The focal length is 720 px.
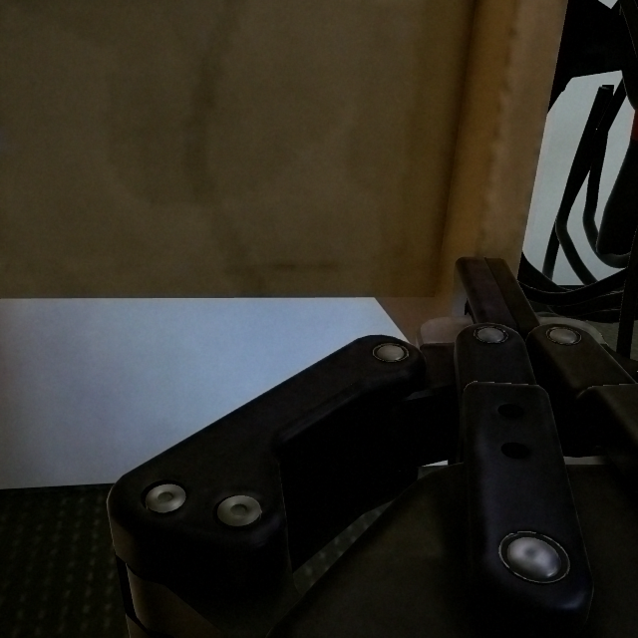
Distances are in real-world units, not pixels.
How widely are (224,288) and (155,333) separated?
83.6 centimetres

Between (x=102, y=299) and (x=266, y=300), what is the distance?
0.22 meters

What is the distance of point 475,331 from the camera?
0.414ft

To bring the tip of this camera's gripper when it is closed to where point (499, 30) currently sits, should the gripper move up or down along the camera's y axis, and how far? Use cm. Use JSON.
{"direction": "up", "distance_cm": 6.1}

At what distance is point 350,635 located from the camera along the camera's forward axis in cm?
7.3

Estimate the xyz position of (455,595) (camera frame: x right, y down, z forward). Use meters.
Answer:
(0.015, 0.030, 0.078)

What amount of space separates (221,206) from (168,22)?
4.5cm

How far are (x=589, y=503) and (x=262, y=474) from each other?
0.04 meters

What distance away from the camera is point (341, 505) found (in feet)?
0.40

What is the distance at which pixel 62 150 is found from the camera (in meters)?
0.17

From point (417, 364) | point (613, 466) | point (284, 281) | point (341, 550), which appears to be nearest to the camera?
point (613, 466)

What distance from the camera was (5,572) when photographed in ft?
2.98

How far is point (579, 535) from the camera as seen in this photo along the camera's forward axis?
3.04 inches

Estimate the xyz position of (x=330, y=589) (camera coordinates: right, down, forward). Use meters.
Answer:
(0.001, 0.030, 0.079)

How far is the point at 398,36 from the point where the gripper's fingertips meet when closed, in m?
0.07

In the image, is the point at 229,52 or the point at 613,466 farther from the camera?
the point at 229,52

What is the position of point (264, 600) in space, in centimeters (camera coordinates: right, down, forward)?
(-0.6, 3.4, 8.5)

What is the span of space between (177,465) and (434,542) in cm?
3.5

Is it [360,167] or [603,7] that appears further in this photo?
[603,7]

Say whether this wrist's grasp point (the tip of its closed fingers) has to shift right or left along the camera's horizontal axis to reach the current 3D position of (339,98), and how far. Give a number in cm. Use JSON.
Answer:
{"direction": "left", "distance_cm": 3.3}

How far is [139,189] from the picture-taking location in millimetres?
178

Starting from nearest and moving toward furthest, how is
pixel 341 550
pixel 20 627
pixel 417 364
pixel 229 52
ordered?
1. pixel 417 364
2. pixel 229 52
3. pixel 20 627
4. pixel 341 550

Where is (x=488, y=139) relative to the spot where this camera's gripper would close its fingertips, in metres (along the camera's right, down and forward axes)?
(0.003, -0.037, 0.000)

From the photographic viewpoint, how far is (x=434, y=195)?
194 millimetres

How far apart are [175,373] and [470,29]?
899 millimetres

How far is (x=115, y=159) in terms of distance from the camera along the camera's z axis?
0.17 meters

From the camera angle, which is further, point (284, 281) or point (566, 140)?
point (566, 140)
